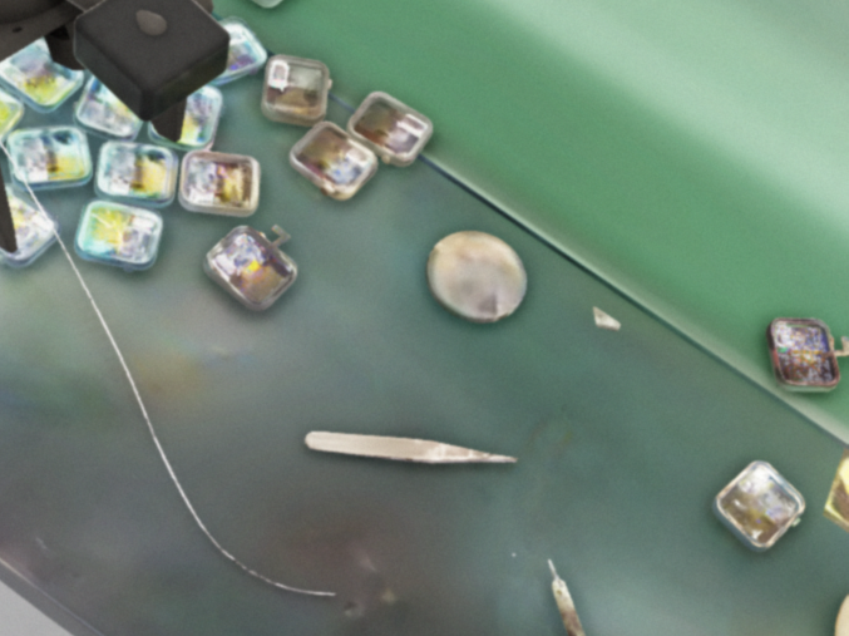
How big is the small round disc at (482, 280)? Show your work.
Physical span ≈ 5.6 cm
Edge pixels: (430, 254), (521, 299)
Span in pixels = √((521 - 430)² + (299 - 254)²) = 102 px
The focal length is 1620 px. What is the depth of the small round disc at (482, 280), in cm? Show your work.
Depth = focal length · physical span / span in pixels = 1620 · 5.6 / 102 = 88.9 cm
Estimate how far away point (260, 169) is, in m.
0.90
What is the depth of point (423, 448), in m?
0.84
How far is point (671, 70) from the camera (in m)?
1.00
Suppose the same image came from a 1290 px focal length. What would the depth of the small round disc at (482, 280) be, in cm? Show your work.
Depth = focal length · physical span / span in pixels = 1290 · 5.6 / 102 = 70.8 cm
